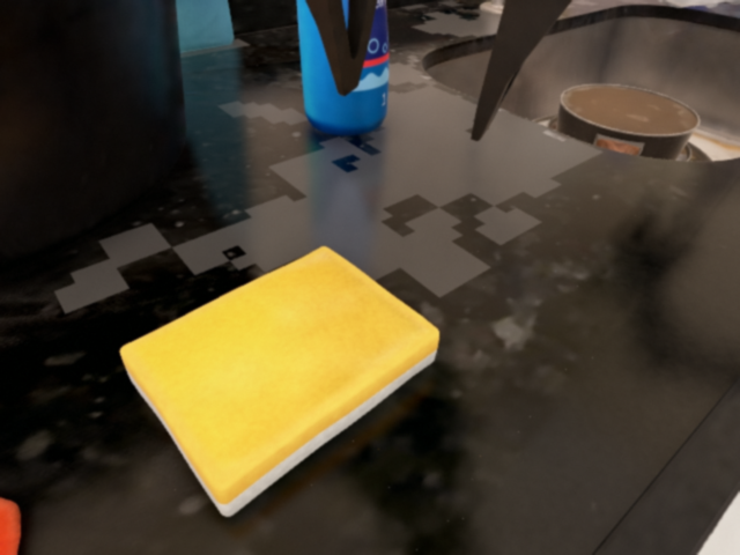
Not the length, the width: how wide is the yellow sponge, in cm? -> ~10.4 centimeters
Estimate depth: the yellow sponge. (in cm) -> ~19.5 centimeters
